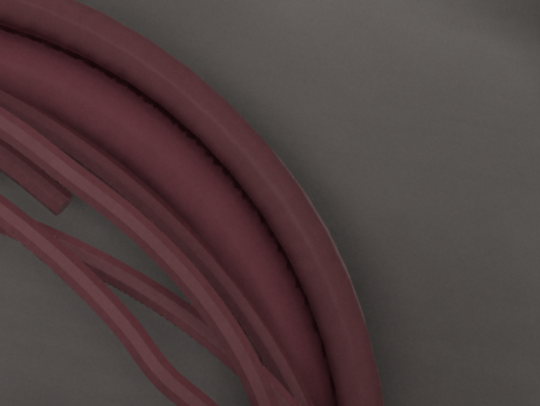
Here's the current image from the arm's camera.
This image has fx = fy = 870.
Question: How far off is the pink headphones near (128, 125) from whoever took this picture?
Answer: ~144 mm

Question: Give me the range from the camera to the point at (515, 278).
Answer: ~173 mm

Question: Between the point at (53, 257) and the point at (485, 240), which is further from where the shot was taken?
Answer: the point at (485, 240)

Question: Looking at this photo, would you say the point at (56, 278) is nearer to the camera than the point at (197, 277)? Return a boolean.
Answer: false

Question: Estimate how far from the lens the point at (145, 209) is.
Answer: ~144 mm

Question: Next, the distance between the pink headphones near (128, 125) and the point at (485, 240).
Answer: ~76 mm

